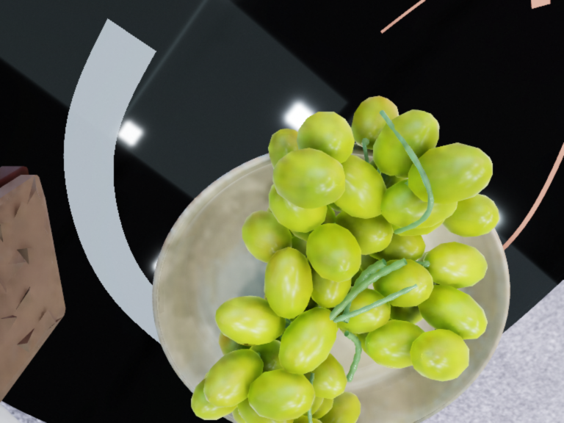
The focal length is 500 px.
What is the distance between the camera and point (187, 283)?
I'd estimate 30.2 cm.

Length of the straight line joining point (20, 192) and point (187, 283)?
It's about 24.4 cm.

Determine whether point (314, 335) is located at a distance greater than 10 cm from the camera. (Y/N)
Y

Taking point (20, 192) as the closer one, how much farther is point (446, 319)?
Just about 14.6 cm.

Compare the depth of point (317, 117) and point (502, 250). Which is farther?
Looks like point (502, 250).

